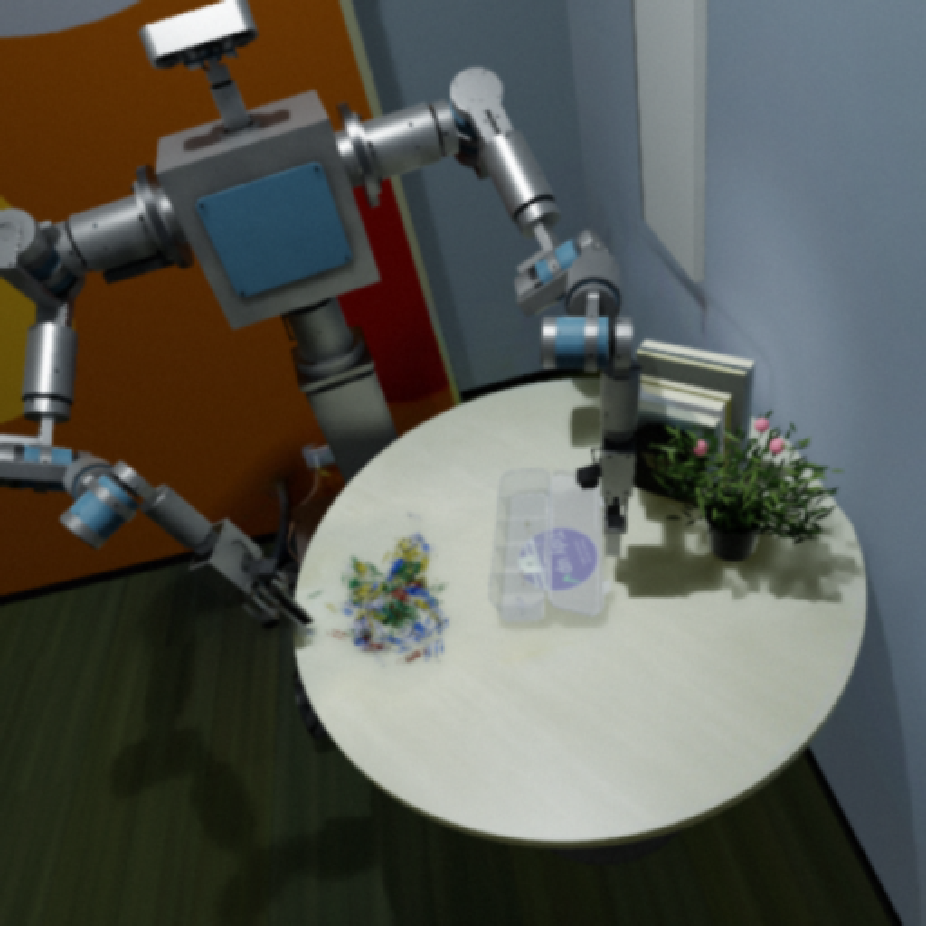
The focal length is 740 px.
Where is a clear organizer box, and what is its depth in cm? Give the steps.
Pixel: (565, 534)
Endpoints: (494, 545), (602, 545)
Size in pixels = 602 - 494 = 108 px
Physical size ≈ 17.2 cm
Depth = focal length · physical size / size in pixels = 740 · 17.2 / 108 = 117.9 cm
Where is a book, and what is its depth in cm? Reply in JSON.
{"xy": [691, 375], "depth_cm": 110.7}
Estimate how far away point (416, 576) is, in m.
1.225
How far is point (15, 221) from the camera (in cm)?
111.9
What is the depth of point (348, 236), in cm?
122.3
